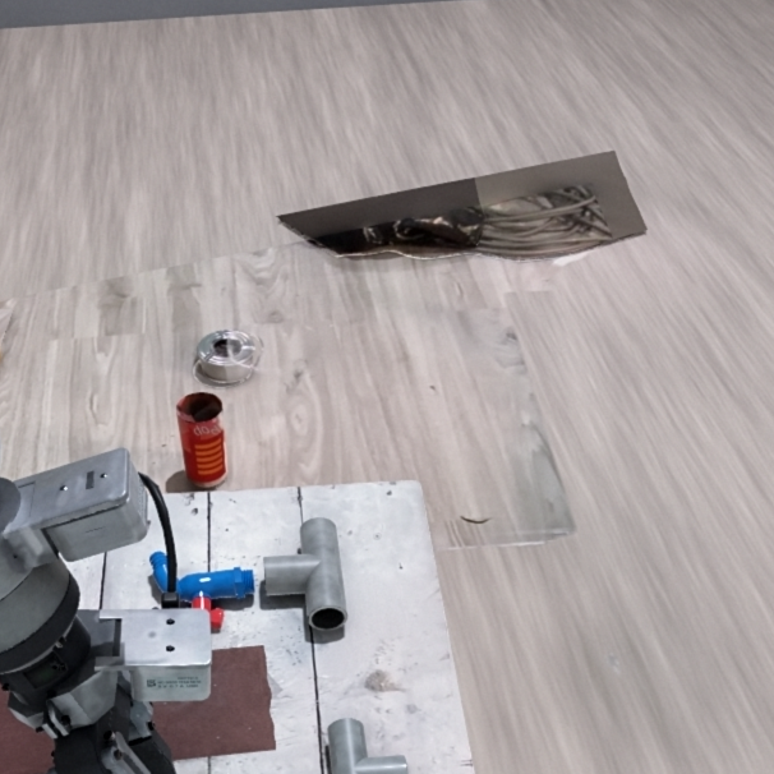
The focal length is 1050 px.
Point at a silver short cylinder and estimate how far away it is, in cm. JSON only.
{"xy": [227, 350], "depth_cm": 150.1}
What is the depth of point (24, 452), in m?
1.390
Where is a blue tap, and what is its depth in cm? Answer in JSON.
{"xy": [234, 584], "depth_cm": 84.8}
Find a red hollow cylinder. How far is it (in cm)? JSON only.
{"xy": [201, 436], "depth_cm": 126.8}
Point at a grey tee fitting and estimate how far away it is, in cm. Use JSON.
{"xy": [307, 566], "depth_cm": 84.7}
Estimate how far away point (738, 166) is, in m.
1.918
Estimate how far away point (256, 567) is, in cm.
88.8
